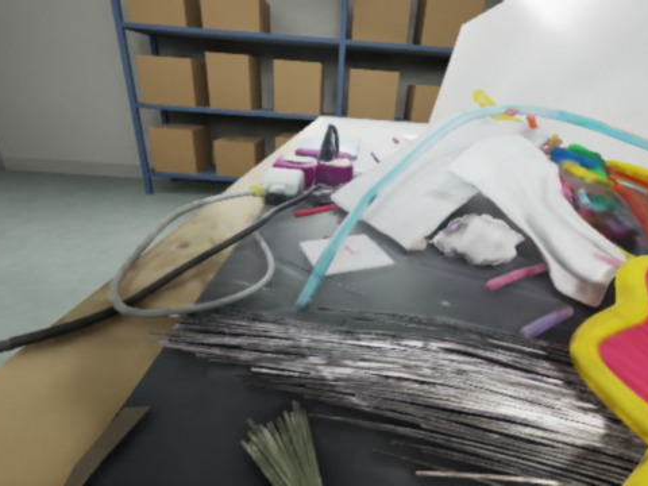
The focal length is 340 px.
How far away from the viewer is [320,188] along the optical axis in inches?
15.06

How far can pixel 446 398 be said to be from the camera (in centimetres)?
13.5

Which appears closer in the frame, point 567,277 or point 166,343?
point 166,343

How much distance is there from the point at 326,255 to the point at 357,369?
74 mm

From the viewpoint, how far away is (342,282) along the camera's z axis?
22.6cm

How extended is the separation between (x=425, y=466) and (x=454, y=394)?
30mm

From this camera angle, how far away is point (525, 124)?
1.000 ft

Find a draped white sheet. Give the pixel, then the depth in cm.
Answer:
(523, 181), 26.3 cm

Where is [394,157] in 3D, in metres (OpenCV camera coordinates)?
(0.075, -0.089, 0.352)

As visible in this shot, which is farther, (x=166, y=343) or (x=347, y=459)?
(x=166, y=343)

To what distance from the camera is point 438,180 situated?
298 mm

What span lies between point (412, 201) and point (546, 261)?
112 millimetres

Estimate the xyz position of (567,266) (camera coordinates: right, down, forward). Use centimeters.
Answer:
(17.5, 1.7, 23.0)

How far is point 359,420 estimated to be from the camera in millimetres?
128

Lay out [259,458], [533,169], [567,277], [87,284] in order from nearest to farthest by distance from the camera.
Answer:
1. [259,458]
2. [567,277]
3. [533,169]
4. [87,284]

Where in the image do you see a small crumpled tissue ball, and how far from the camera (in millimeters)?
(478,239), 248 millimeters

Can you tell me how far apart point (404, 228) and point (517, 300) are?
0.098m

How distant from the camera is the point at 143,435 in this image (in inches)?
5.00

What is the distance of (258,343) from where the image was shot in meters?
0.161
